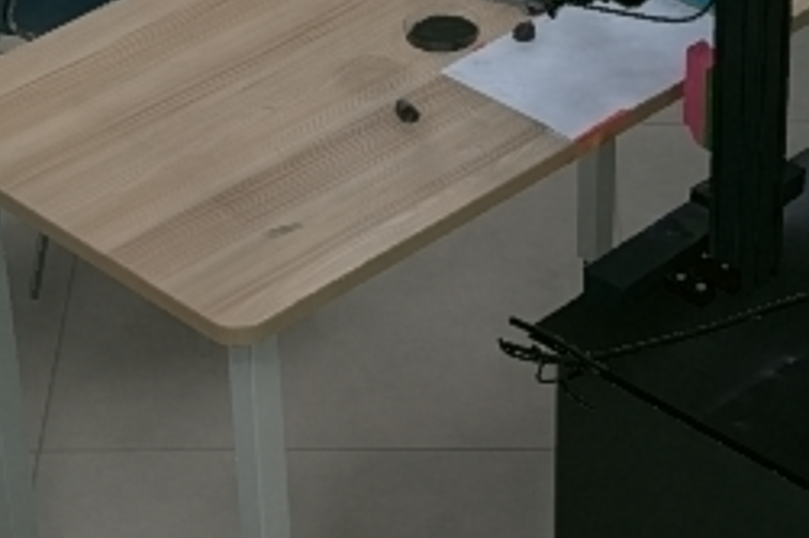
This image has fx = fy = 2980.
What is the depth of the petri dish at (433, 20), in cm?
340.6
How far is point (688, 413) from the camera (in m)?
3.19
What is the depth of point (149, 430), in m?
4.05
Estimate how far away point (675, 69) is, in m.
3.33
